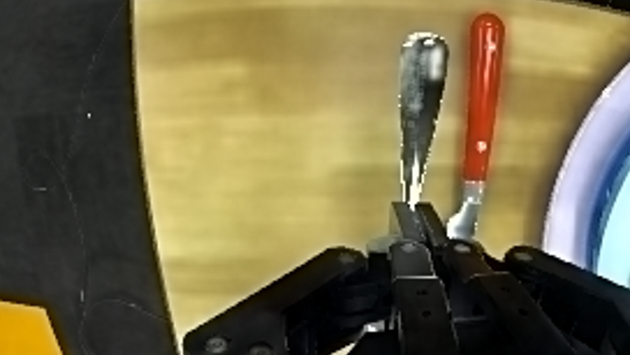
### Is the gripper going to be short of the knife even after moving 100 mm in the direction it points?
No

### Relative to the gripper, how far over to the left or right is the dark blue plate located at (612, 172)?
Right: 124 mm

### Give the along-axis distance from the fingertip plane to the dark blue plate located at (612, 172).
35 mm

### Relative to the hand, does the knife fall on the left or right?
Right

